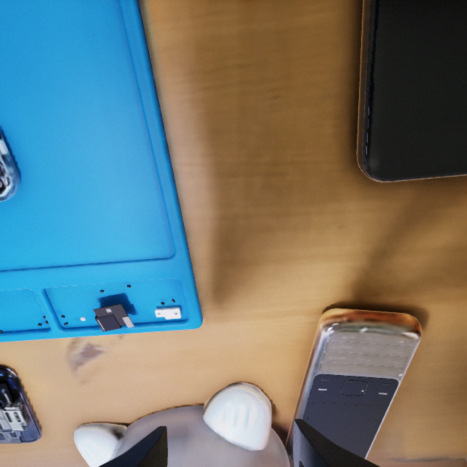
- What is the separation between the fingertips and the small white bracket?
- 61 mm
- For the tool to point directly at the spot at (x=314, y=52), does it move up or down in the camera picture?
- up
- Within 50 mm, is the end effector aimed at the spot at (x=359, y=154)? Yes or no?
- no
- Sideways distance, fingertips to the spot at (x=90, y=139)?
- 48 mm left
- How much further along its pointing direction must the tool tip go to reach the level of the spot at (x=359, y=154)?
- 13 mm
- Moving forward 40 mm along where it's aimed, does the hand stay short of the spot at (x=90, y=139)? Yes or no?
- no
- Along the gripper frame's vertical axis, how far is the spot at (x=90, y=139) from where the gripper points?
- 104 mm up
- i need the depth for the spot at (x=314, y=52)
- 148 mm
